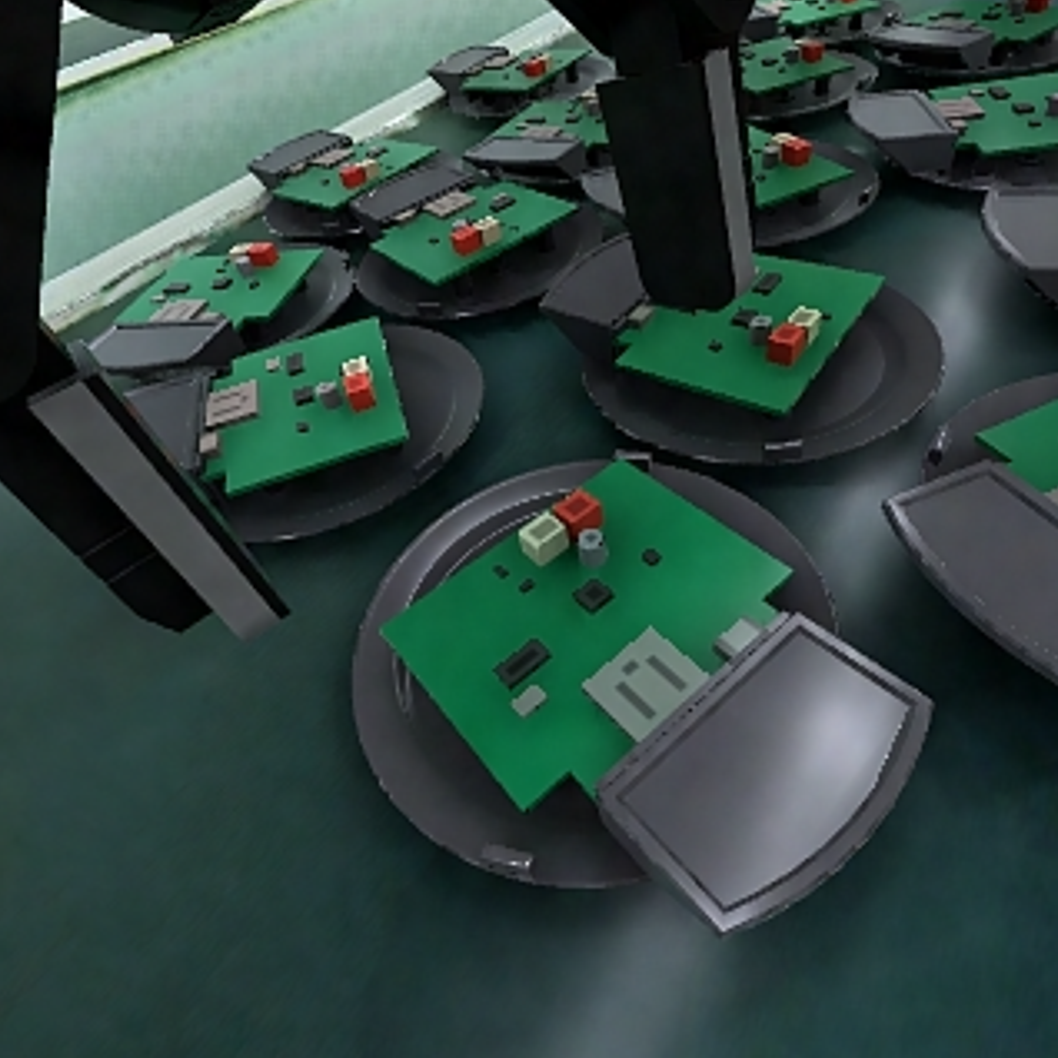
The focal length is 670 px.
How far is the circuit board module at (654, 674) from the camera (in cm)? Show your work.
True span ≈ 8.2 cm
Edges: (469, 861), (794, 535)
Span in the image = √((794 - 469)² + (861 - 535)²) = 460 px
Distance = focal length · true span / span in the image = 670 · 8.2 / 460 = 11.9 cm
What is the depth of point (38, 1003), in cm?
10.3
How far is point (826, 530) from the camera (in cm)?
13.9
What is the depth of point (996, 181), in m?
0.219
